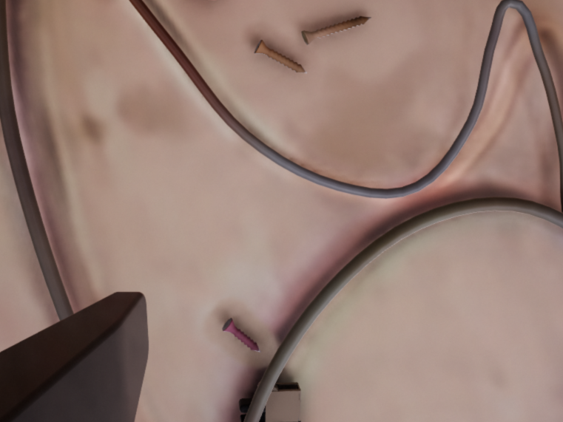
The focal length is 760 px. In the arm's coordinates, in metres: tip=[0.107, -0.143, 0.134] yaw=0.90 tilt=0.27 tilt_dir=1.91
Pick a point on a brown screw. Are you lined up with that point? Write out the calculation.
Brown screw: pixel (334, 28)
Spot straight below the gripper: (254, 190)
Gap right in the picture: about 0.030 m
Gap up in the picture: about 0.063 m
Picture right, in the arm's axes = (cos(yaw), sin(yaw)) = (cos(0.90), sin(0.90)) = (0.622, 0.783)
Picture up, in the arm's axes = (-sin(yaw), cos(yaw)) = (-0.783, 0.622)
Move = gap right * picture right + gap up * picture up = 0.030 * (0.622, 0.783) + 0.063 * (-0.783, 0.622) = (-0.031, 0.063) m
Goal = tip + move = (0.107, -0.143) + (-0.031, 0.063) = (0.076, -0.080) m
Length of the move = sqrt((-0.031)^2 + 0.063^2) = 0.070 m
Lined up (within 0.02 m)? 0.070 >= 0.02, so no
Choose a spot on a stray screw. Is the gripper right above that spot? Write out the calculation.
Stray screw: pixel (277, 56)
Spot straight below the gripper: (254, 190)
Gap right in the picture: about 0.008 m
Gap up in the picture: about 0.052 m
Picture right, in the arm's axes = (cos(yaw), sin(yaw)) = (cos(0.90), sin(0.90)) = (0.622, 0.783)
Picture up, in the arm's axes = (-sin(yaw), cos(yaw)) = (-0.783, 0.622)
Move = gap right * picture right + gap up * picture up = 0.008 * (0.622, 0.783) + 0.052 * (-0.783, 0.622) = (-0.036, 0.039) m
Goal = tip + move = (0.107, -0.143) + (-0.036, 0.039) = (0.071, -0.104) m
Length of the move = sqrt((-0.036)^2 + 0.039^2) = 0.053 m
Lined up (within 0.02 m)? 0.053 >= 0.02, so no
